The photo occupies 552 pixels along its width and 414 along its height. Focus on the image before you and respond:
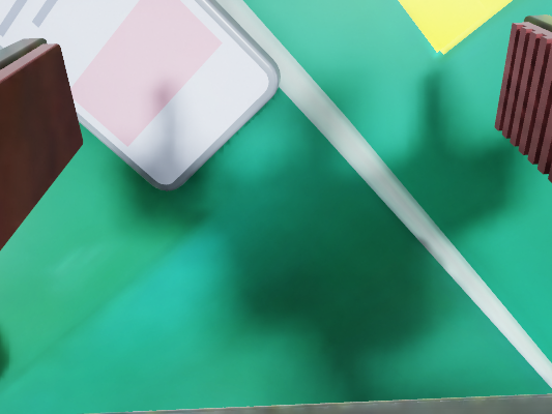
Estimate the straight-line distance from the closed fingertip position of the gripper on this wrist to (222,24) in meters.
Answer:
0.074

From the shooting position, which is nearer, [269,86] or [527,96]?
[527,96]

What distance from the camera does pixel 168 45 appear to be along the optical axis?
7.45 inches

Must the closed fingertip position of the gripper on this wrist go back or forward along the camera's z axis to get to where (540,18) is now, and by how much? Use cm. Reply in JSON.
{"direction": "back", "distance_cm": 2.1}

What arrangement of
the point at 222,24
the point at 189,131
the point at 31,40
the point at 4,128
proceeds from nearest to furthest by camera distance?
the point at 4,128 < the point at 31,40 < the point at 222,24 < the point at 189,131

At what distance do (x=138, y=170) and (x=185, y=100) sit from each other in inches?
1.47

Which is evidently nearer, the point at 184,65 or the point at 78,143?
the point at 78,143

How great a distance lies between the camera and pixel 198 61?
191mm

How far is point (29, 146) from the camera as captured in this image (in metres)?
0.088

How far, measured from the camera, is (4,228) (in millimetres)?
79

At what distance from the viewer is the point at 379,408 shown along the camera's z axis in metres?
0.024

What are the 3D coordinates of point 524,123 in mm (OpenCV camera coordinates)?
(46, -15, 98)

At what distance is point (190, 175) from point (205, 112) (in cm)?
2.8

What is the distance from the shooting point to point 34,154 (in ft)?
0.295

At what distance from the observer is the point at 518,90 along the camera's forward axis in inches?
3.98

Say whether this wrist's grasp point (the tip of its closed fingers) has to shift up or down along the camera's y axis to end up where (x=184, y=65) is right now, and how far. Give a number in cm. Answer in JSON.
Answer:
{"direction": "up", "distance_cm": 1.9}

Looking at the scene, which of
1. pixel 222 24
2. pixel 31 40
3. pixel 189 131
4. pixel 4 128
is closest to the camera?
pixel 4 128

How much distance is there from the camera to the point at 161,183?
0.217 m

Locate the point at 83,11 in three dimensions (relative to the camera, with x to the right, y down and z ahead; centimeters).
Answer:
(-6.8, -6.9, 18.8)

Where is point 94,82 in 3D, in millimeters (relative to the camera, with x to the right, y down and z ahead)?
(-68, -47, 200)

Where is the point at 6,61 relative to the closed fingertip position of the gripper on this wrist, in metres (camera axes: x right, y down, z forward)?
(-0.047, 0.008, -0.032)

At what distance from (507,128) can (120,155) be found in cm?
15.4

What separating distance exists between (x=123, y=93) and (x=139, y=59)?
1.5cm

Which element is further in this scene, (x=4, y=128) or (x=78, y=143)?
(x=78, y=143)

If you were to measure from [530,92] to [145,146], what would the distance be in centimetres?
15.1

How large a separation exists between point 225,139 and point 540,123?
0.428 feet

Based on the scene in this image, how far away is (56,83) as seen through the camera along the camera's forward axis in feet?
0.329
